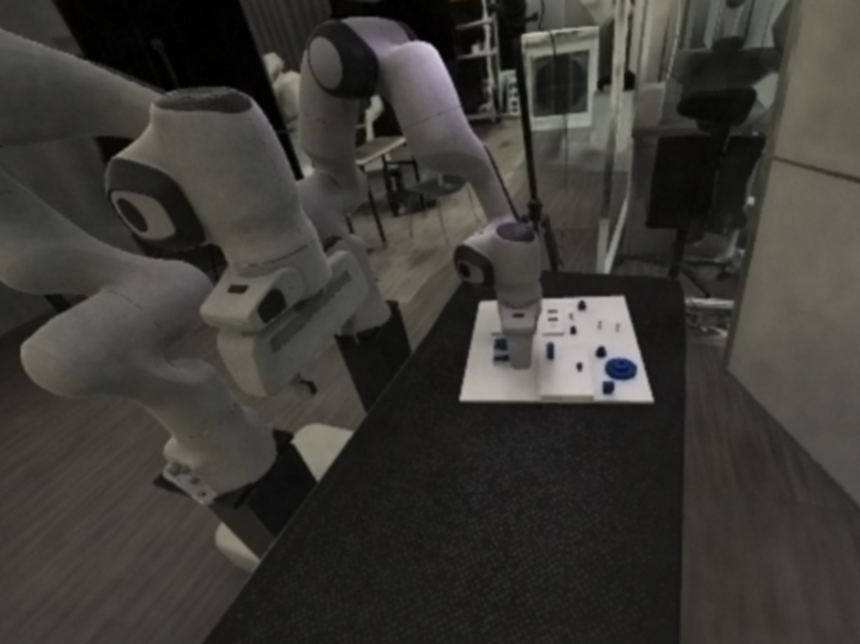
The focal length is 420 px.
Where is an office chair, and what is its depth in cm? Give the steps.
Location: (687, 191)
Edge pixels: (654, 166), (744, 199)
Span in the image = √((744 − 654)² + (199 − 166)²) = 96 px
True span ≈ 43.6 cm
Distance from the camera = focal length × true span / span in the image = 420 × 43.6 / 96 = 190.8 cm
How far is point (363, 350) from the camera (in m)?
1.154
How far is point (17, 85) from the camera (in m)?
0.394
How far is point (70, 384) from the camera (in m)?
0.516
